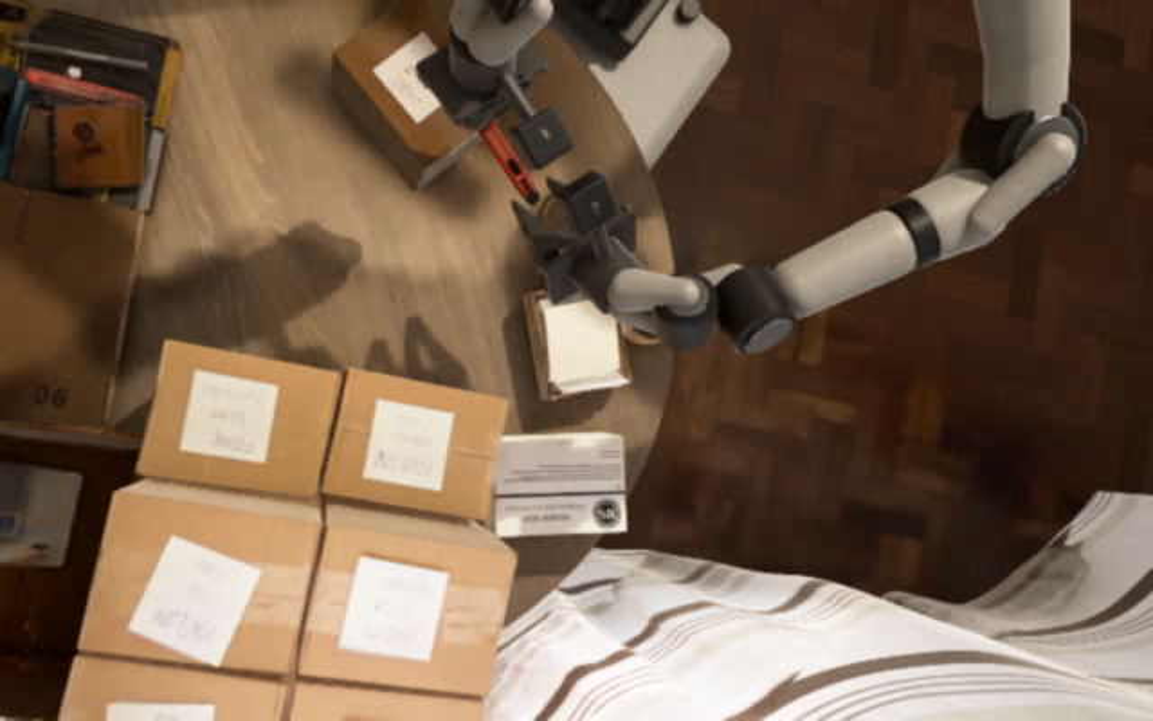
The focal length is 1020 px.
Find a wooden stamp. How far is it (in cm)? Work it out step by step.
Location: (101, 139)
Edge pixels: (99, 104), (99, 187)
Size in pixels = 187 − 104 = 83 px
Actual size ≈ 8.6 cm
Depth = focal length × actual size ÷ size in pixels = 1020 × 8.6 ÷ 83 = 105.7 cm
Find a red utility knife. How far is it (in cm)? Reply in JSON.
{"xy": [508, 164], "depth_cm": 98.8}
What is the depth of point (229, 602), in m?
0.735
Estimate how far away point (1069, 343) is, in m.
2.283
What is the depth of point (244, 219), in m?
1.117
